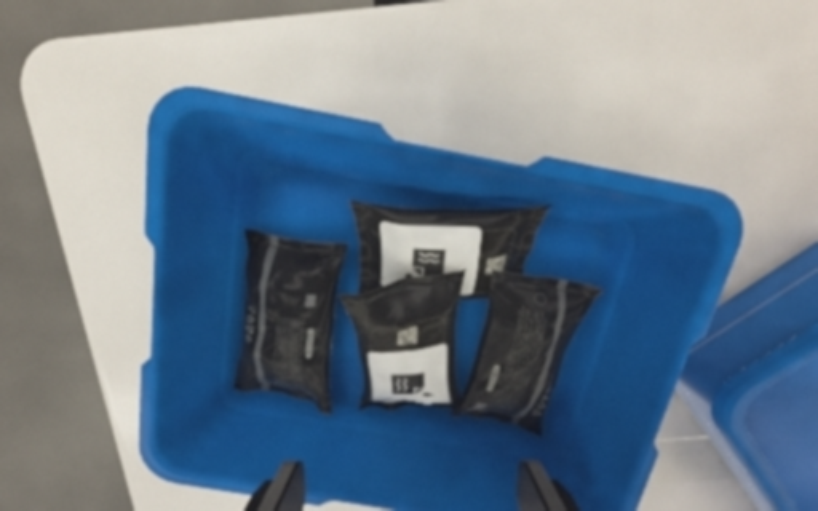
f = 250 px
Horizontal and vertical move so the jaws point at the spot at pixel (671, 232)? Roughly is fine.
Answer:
Roughly 17 centimetres to the right and 9 centimetres up.
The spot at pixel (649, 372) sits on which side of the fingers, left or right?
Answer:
Looks like right.
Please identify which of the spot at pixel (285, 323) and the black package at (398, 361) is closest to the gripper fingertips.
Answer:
the black package at (398, 361)
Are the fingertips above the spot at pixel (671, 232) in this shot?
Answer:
No.
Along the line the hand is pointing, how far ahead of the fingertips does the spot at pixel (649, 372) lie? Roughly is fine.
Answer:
6 centimetres from the fingertips.
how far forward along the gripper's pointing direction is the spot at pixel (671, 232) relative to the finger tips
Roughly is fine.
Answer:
7 centimetres forward.
